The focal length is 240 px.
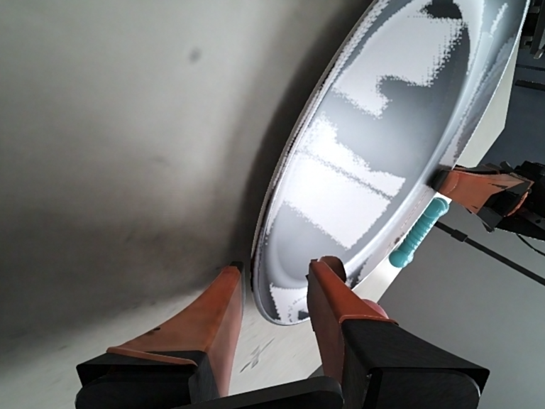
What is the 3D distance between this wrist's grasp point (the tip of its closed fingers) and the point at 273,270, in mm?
32

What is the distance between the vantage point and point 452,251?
1224 millimetres

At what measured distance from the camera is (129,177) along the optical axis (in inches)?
2.74

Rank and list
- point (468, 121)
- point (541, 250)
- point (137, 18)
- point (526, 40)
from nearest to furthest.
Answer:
point (137, 18) < point (468, 121) < point (526, 40) < point (541, 250)

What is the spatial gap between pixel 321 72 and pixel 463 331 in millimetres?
1577

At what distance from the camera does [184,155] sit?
3.04 inches

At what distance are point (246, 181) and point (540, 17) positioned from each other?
0.335m

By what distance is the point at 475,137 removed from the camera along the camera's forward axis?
0.388 meters

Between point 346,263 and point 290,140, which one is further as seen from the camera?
point 346,263

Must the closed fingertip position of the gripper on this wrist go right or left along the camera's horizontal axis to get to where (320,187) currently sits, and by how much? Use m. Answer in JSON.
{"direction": "right", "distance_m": 0.025}

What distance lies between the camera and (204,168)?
8.5 cm

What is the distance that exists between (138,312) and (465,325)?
1570 millimetres

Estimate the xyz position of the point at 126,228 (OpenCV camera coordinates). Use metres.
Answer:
(-0.046, 0.007, 0.077)

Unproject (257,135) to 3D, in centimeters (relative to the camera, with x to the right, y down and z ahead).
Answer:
(-0.6, -2.6, 9.2)

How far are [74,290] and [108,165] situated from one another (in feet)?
0.142

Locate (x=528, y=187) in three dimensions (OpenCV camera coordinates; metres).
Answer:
(0.242, -0.016, 0.231)

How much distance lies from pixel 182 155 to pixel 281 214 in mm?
64

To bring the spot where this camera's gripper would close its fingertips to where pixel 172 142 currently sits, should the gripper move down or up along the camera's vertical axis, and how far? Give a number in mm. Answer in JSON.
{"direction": "up", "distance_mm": 55}

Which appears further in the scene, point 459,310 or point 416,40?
point 459,310

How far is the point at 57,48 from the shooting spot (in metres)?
0.048

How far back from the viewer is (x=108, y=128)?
6.0 cm

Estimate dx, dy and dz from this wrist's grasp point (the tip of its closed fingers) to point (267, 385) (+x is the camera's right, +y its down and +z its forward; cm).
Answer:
(-1.0, 21.4, 21.7)

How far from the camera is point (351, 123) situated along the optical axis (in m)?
0.126

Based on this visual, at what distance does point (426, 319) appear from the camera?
4.251ft

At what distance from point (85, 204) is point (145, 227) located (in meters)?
0.019

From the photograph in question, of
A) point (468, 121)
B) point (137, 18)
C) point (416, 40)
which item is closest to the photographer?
point (137, 18)

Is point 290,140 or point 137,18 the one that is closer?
point 137,18
